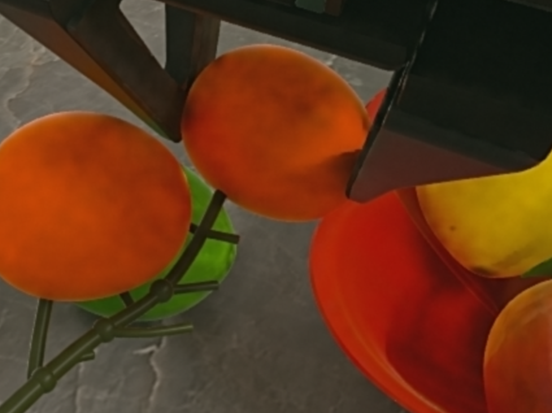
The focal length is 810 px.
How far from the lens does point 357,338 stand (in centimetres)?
20.4

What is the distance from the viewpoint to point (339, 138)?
0.564 ft

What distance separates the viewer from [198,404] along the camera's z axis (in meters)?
0.242

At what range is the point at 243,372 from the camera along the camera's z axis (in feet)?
0.830

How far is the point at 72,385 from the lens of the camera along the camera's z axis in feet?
0.786

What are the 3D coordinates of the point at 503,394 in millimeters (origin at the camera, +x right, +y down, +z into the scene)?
(48, 41, 187)

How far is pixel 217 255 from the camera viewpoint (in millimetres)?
244

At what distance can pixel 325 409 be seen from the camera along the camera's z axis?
0.247m

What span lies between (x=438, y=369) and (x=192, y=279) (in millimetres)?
73

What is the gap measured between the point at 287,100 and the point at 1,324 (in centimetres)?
13.8

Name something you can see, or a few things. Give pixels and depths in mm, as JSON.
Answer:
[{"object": "small orange fruit", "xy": [53, 233], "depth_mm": 138}]

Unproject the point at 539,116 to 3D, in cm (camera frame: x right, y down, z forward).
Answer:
(3.0, -1.0, 10.2)

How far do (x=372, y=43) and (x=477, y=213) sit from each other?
14.7 cm

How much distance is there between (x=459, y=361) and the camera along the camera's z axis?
253mm
